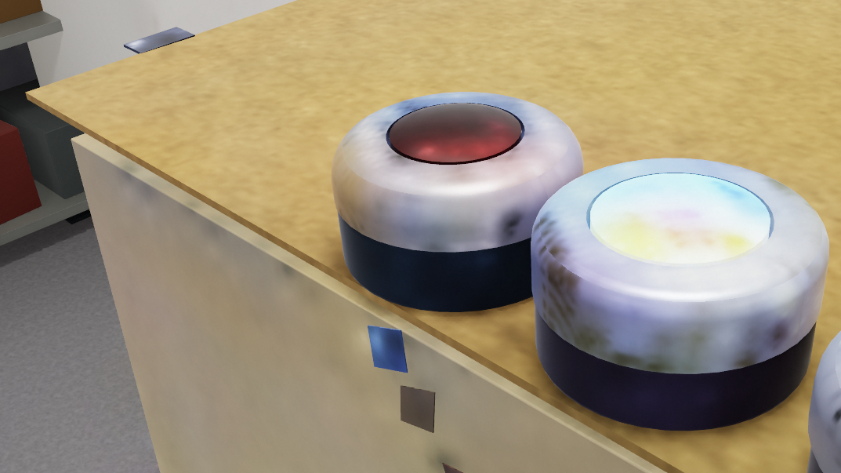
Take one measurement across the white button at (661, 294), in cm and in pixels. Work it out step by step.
True span ≈ 6.8 cm
Opposite edges: (532, 294), (823, 294)
Span in the image = 823 − 532 = 291 px
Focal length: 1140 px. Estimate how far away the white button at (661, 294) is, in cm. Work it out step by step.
Distance from the camera = focal length × true span ÷ span in the image = 1140 × 6.8 ÷ 291 = 26.6 cm
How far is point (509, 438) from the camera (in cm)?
30.2
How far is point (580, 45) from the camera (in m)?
0.480
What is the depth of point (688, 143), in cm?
40.0
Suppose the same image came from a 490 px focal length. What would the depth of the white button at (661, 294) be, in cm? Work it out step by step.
Distance from the camera = focal length × true span ÷ span in the image = 490 × 6.8 ÷ 291 = 11.5 cm
